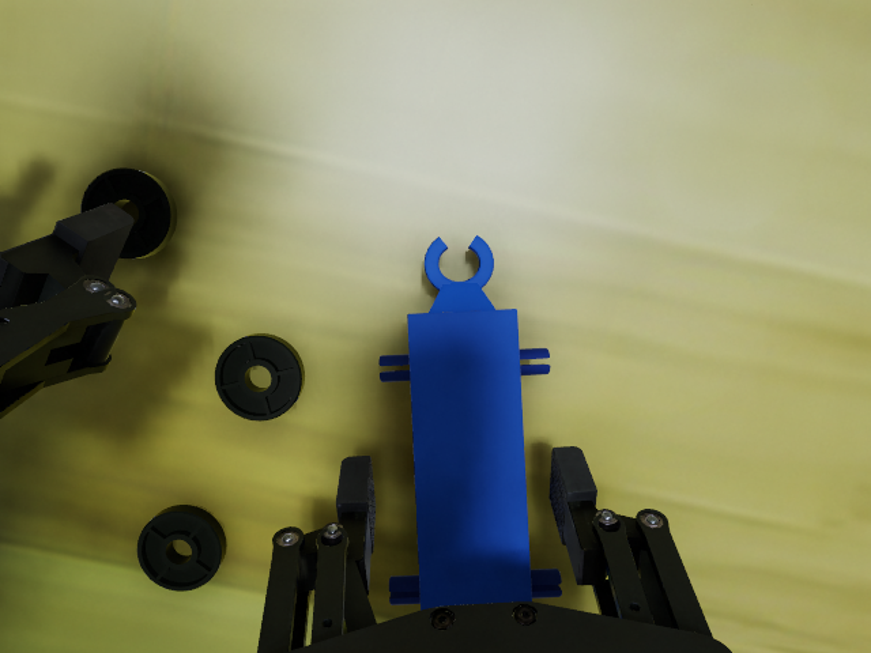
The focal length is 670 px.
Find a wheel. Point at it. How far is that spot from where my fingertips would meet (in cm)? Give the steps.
Where the fingertips would meet: pixel (463, 486), depth ≈ 18.1 cm
Wheel: pixel (169, 566), depth ≈ 21.3 cm
Ahead = object depth - fingertip depth = 21.3 - 18.1 = 3.2 cm
Right of the fingertips ≈ -9.2 cm
Down from the fingertips ≈ 3.3 cm
Distance = sqrt(ahead^2 + right^2 + down^2) = sqrt(3.2^2 + (-9.2)^2 + 3.3^2) = 10.3 cm
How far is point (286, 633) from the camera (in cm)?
13.2
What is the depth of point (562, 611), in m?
0.13
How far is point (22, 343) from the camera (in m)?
0.11
